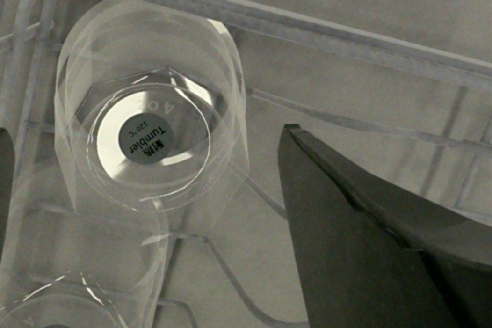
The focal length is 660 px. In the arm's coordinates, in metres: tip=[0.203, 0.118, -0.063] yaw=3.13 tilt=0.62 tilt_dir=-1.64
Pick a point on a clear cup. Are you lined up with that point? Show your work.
Clear cup: pixel (149, 93)
Where the gripper would land if lowered straight down: (138, 101)
Gap right in the picture ~ 0.003 m
Gap up in the picture ~ 0.002 m
Picture right, in the arm's axes = (cos(yaw), sin(yaw)) = (cos(3.13), sin(3.13)) = (-1.000, 0.012)
Picture up, in the arm's axes = (-sin(yaw), cos(yaw)) = (-0.012, -1.000)
Move = gap right * picture right + gap up * picture up = 0.003 * (-1.000, 0.012) + 0.002 * (-0.012, -1.000) = (-0.003, -0.002) m
Goal = tip + move = (0.203, 0.118) + (-0.003, -0.002) = (0.200, 0.116) m
Length of the move = sqrt((-0.003)**2 + (-0.002)**2) = 0.004 m
Lined up (within 0.02 m)? 0.004 < 0.02, so yes
